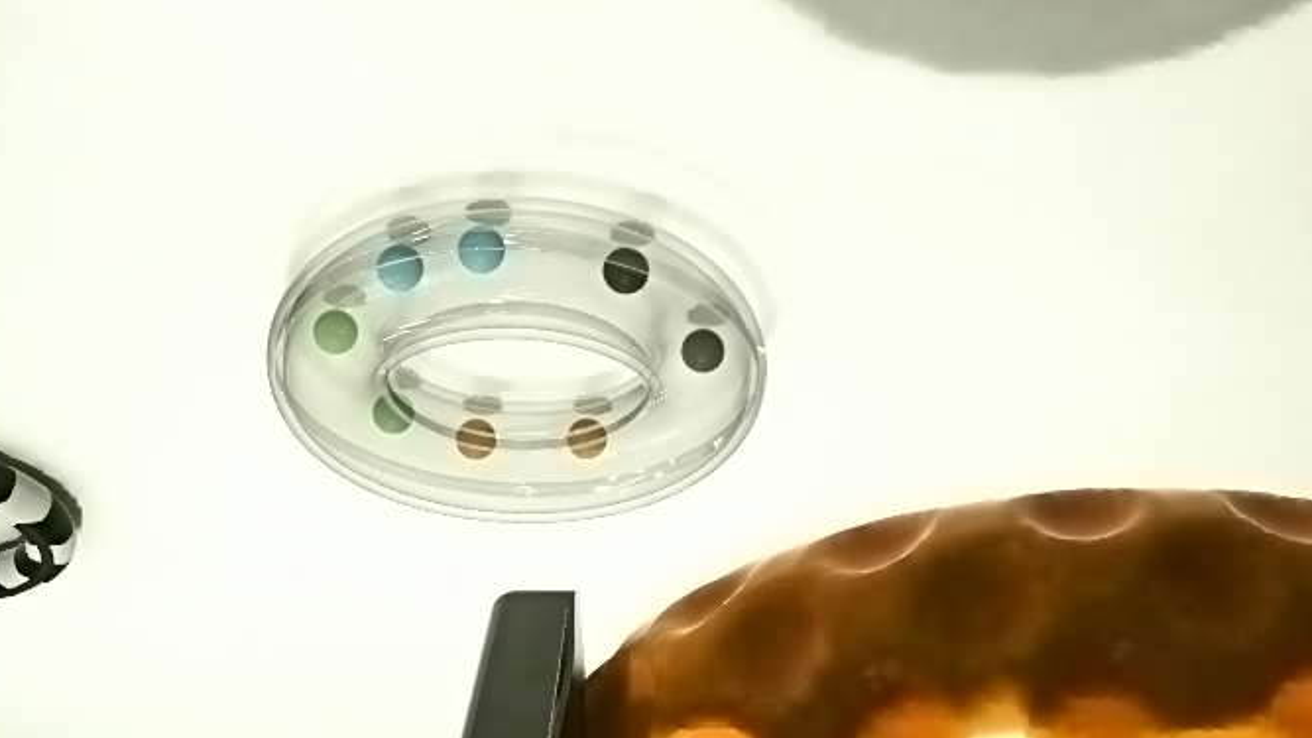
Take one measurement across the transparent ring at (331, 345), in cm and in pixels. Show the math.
Physical size: about 8.1 cm
Edge pixels: (265, 360), (767, 360)
Size in pixels = 767 - 265 = 502 px
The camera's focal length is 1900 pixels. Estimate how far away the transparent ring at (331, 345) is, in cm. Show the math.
Distance = focal length * physical size / size in pixels = 1900 * 8.1 / 502 = 30.7 cm
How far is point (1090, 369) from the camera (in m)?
0.348
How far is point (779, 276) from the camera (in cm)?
32.1
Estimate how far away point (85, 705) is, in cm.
48.4
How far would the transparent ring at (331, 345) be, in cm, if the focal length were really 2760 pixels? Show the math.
Distance = focal length * physical size / size in pixels = 2760 * 8.1 / 502 = 44.5 cm
